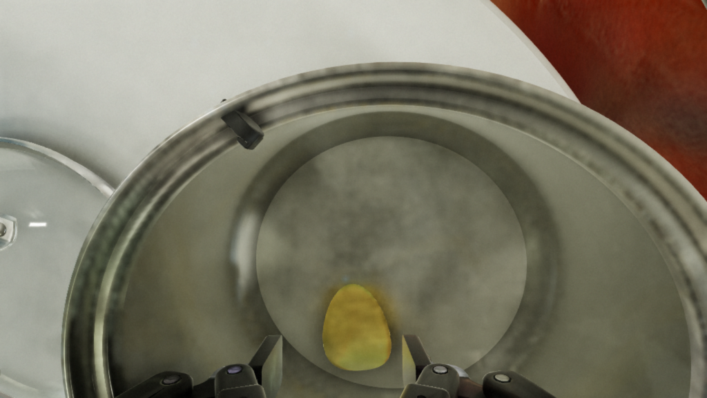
Q: Is the surface at <671, 242> more remote from the camera than the toy food near <348, 325>?
a) No
b) Yes
A: a)
Q: Looking at this photo, what's the depth of the surface at <311, 271>?
a) 11.9 centimeters
b) 18.8 centimeters
A: b)
Q: Estimate the distance between the camera and the surface at <487, 281>.
a) 17.9 centimeters
b) 4.3 centimeters
c) 11.2 centimeters
d) 7.0 centimeters
A: a)
Q: Compute the depth of the surface at <268, 19> in camera coordinates.
a) 16.7 centimeters
b) 35.5 centimeters
A: a)
Q: Which is the more distant of the surface at <661, 1> and the surface at <116, 110>?
a) the surface at <116, 110>
b) the surface at <661, 1>
A: a)
